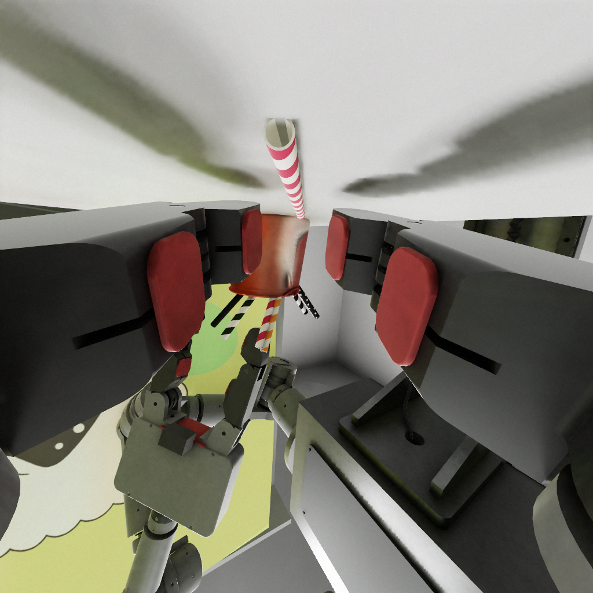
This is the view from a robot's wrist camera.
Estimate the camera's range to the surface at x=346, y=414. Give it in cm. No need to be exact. 40 cm.
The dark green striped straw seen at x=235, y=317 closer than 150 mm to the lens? No.
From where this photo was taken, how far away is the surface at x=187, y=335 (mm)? 79 mm.
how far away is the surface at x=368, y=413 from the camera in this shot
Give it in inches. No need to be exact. 14 in.
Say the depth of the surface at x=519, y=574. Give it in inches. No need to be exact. 8 in.
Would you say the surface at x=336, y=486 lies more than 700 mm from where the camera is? No.
